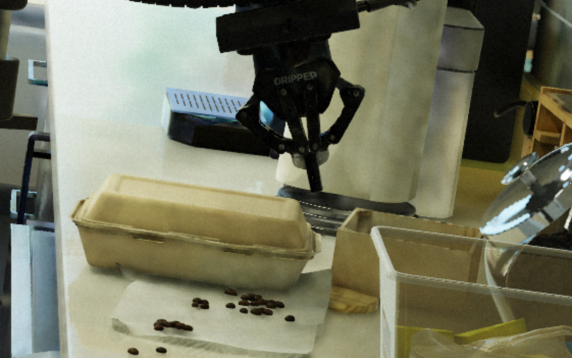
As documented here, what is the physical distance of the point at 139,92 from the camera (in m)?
3.713

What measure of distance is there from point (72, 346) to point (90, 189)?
2.274 feet

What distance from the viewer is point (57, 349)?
250.9cm

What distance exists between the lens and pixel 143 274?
2615 millimetres

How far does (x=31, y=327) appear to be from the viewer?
2.577m

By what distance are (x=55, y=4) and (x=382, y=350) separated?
2.188m

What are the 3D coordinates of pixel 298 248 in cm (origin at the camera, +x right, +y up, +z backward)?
(1.1, -6.4, -259.8)

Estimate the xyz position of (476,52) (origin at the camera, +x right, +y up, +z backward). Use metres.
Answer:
(0.213, 0.141, -3.115)

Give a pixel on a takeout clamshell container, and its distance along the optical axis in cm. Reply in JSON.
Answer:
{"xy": [165, 228], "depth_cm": 259.8}

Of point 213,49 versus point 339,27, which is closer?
point 339,27

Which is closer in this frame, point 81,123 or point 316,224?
point 316,224

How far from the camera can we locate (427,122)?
2.983 metres

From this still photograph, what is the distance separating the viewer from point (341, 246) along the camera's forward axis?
265.9 cm

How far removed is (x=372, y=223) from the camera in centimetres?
278.0

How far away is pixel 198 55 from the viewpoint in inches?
163.11

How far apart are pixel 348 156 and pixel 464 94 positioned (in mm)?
242

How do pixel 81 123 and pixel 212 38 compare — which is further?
pixel 212 38

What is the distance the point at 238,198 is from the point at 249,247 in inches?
4.17
